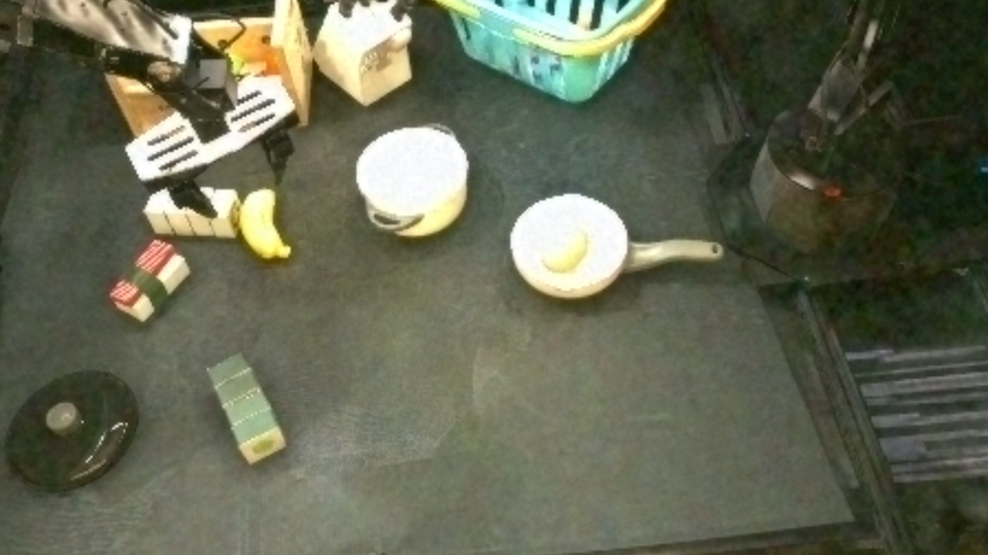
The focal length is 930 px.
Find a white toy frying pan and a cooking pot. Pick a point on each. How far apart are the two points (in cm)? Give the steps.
White toy frying pan: pixel (617, 254), depth ≈ 93.2 cm
Cooking pot: pixel (432, 181), depth ≈ 101.7 cm
Difference across the image ≈ 20.4 cm
Depth difference = 101.7 - 93.2 = 8.5 cm
Distance = sqrt(difference across the image^2 + depth difference^2) = sqrt(20.4^2 + 8.5^2) = 22.1 cm
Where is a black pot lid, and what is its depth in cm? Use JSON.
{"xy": [84, 419], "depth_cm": 84.4}
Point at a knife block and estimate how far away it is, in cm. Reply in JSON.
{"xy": [342, 60], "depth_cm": 106.8}
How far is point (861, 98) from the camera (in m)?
0.796
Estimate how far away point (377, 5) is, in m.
1.026
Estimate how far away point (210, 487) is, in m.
0.813
